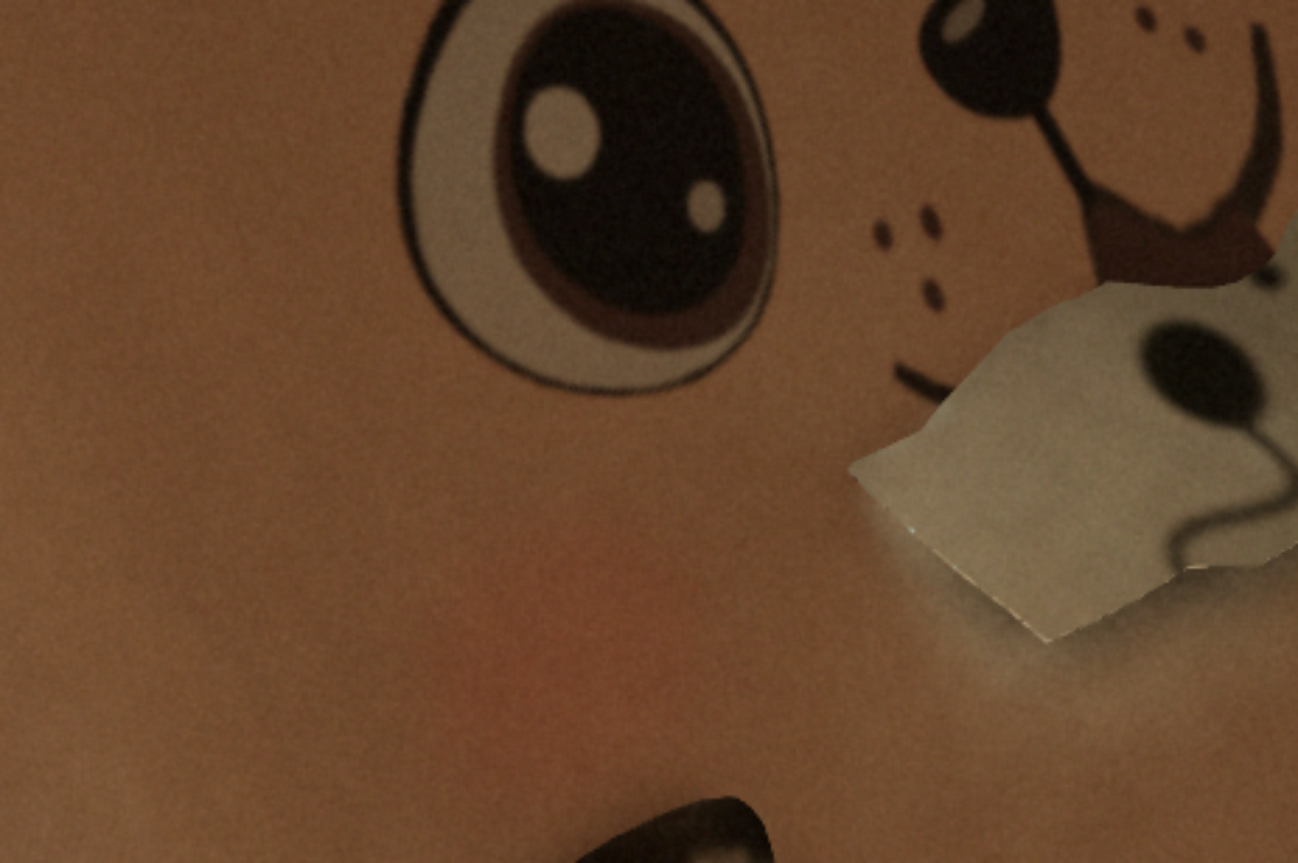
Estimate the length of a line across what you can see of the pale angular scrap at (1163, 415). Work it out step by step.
Actual size ≈ 4.0 cm
Edge pixels: (1096, 289), (1243, 565)
Apparent size = √((1243 - 1096)² + (565 - 289)²) = 313 px
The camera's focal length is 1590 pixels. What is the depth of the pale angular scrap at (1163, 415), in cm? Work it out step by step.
Distance from the camera = focal length × actual size / apparent size = 1590 × 4.0 / 313 = 20.3 cm
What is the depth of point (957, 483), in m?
0.198
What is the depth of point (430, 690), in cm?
17.6
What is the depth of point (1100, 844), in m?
0.178
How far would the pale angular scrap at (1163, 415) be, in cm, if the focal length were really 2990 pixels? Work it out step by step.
Distance from the camera = focal length × actual size / apparent size = 2990 × 4.0 / 313 = 38.2 cm
